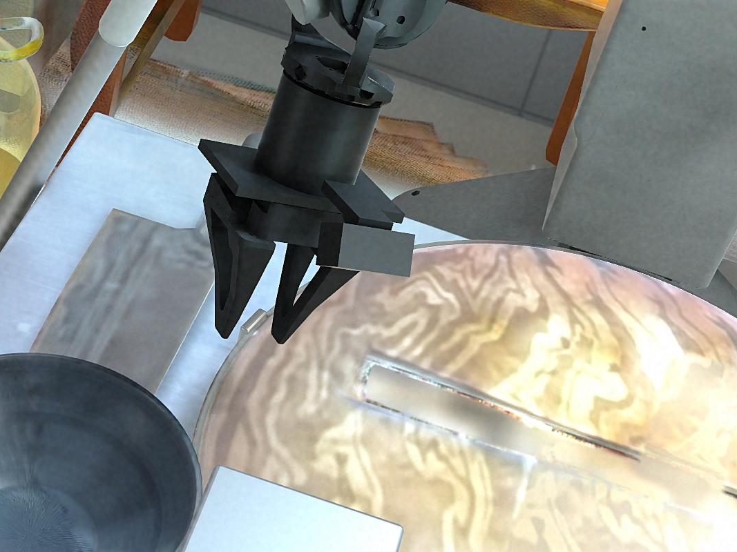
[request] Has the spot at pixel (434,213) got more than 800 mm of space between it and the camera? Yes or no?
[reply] yes
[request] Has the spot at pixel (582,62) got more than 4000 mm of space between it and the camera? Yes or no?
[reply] no
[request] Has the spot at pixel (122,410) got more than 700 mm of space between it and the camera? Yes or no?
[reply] yes
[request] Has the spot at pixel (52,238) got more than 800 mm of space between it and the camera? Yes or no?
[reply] yes
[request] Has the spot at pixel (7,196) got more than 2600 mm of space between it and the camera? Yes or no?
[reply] no
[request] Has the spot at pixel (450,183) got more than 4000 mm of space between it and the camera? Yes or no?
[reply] no
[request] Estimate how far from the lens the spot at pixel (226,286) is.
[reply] 891 mm
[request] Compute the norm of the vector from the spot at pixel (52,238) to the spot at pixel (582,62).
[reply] 1557 mm
